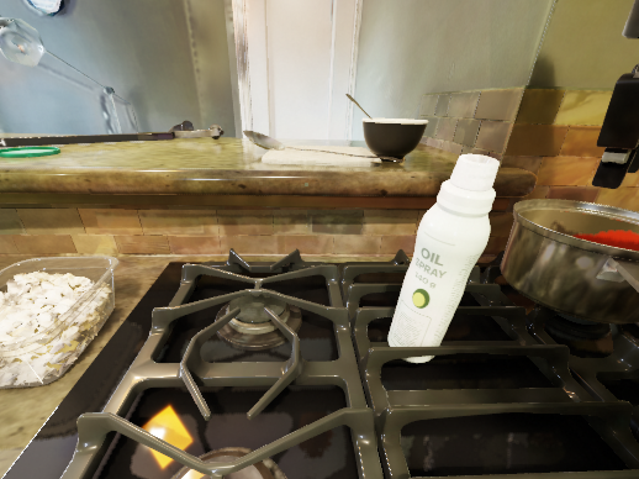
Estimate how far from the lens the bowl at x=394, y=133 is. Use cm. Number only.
48.9
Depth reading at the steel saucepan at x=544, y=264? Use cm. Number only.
33.2
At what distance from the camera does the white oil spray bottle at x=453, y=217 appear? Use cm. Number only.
21.8
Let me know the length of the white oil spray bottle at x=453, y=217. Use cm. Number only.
17.3
